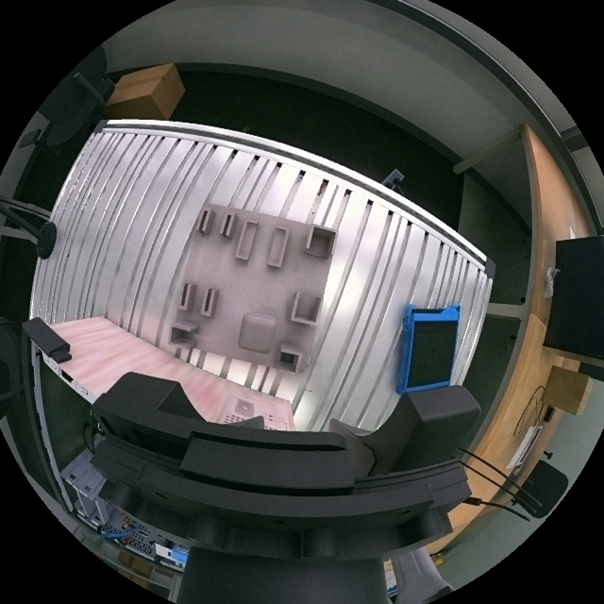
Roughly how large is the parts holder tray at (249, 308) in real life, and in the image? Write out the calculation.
True size ≈ 21.7 cm
Edges: (235, 359), (269, 215)
Size in pixels = √((269 − 235)² + (359 − 215)²) = 148 px
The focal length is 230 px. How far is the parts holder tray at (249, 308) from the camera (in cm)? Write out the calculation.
Distance = focal length × true size ÷ size in pixels = 230 × 21.7 ÷ 148 = 33.7 cm
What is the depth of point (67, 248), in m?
0.265
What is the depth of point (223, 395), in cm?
26.1
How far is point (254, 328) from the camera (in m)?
0.173
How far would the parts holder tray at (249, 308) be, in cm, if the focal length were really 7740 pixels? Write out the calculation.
Distance = focal length × true size ÷ size in pixels = 7740 × 21.7 ÷ 148 = 1134.9 cm
